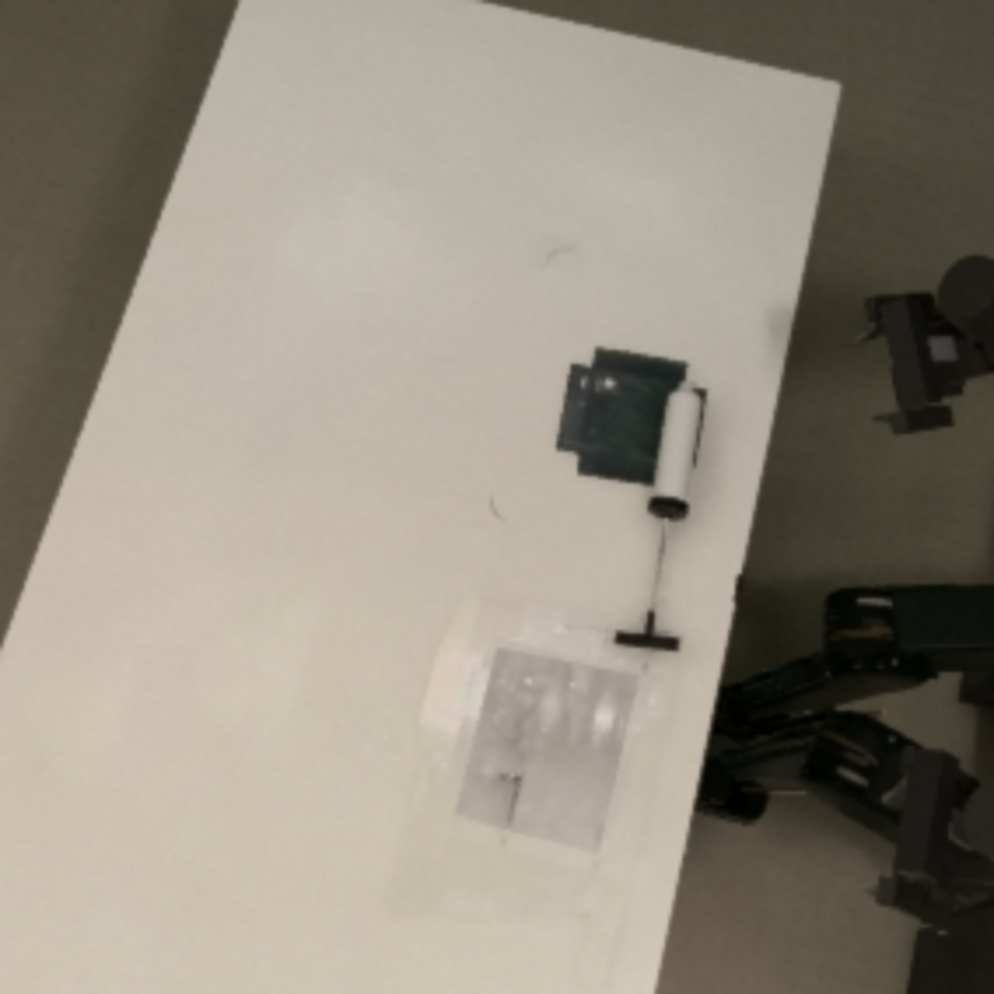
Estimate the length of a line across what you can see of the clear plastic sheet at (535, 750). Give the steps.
Actual span ≈ 31.1 cm
Opposite edges: (500, 913), (567, 609)
Apparent span = √((567 - 500)² + (913 - 609)²) = 311 px
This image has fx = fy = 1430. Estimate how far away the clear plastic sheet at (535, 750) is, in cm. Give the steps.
Distance = focal length × actual span / apparent span = 1430 × 31.1 / 311 = 143.0 cm
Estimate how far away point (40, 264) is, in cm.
236.2
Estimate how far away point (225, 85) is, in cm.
162.3
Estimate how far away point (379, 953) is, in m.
1.35
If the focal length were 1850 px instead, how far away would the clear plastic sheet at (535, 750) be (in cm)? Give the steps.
Distance = focal length × actual span / apparent span = 1850 × 31.1 / 311 = 185.0 cm
